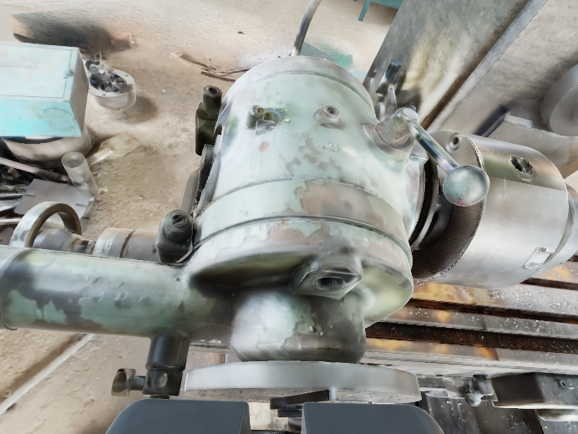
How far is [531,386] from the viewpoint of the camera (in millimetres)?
439

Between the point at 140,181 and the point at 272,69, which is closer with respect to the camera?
the point at 272,69

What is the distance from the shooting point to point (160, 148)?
181.1cm

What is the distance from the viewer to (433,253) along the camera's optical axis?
28.3cm

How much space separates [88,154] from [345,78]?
1845mm

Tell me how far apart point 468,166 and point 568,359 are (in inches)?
16.78

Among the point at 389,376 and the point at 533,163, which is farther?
the point at 533,163

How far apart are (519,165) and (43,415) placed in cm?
148.8

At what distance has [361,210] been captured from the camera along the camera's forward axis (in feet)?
0.606

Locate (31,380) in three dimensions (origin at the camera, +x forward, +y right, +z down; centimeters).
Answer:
(102.3, -93.2, 58.9)

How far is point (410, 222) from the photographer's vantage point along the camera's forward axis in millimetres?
241

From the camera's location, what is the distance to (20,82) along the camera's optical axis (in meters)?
1.291

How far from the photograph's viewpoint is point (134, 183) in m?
1.624

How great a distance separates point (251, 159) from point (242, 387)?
13.9cm

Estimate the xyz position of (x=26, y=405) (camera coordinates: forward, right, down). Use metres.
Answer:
(0.999, -0.930, 0.665)

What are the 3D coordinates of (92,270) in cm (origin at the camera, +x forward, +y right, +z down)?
(18.4, -12.6, 3.4)

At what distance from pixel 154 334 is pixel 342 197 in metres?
0.149

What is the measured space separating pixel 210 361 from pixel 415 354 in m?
1.093

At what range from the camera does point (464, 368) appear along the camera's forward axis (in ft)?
1.412

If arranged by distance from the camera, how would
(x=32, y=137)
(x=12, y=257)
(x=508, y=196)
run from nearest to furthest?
(x=12, y=257) → (x=508, y=196) → (x=32, y=137)

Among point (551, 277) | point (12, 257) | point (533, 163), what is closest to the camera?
point (12, 257)

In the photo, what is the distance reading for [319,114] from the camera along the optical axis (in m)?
0.221

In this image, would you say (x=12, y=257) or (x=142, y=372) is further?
(x=142, y=372)
